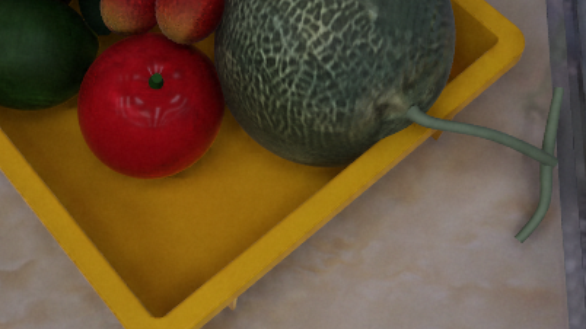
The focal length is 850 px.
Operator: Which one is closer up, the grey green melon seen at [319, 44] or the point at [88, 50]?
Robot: grey green melon seen at [319, 44]
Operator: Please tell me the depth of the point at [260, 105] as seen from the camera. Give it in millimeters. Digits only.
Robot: 417
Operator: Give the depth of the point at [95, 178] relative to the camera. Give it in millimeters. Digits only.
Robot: 467
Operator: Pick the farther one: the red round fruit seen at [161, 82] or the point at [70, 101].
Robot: point at [70, 101]
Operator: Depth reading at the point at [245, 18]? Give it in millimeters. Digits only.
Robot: 405
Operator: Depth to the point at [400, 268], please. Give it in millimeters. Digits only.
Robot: 456
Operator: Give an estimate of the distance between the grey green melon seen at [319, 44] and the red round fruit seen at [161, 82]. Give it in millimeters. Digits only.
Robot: 87
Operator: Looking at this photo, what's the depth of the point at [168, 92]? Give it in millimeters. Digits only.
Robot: 424
